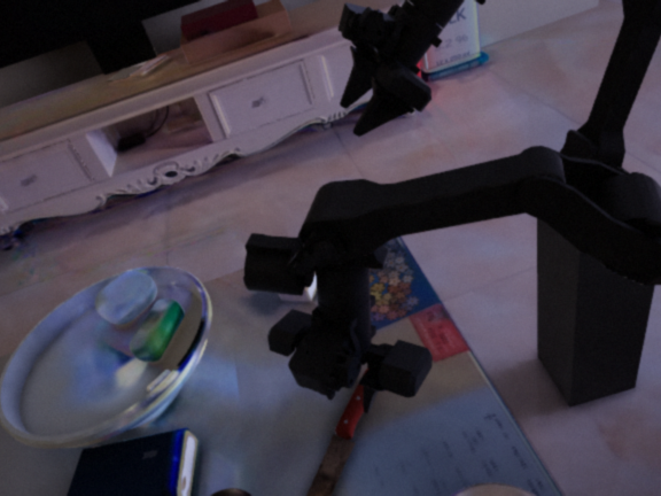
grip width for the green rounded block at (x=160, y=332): 4.8 cm.
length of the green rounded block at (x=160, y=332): 9.7 cm.
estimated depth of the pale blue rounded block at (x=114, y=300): 77.1 cm.
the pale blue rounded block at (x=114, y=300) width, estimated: 9.1 cm.
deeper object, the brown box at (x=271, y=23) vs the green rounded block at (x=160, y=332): The brown box.
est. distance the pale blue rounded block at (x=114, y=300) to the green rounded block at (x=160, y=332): 11.1 cm.
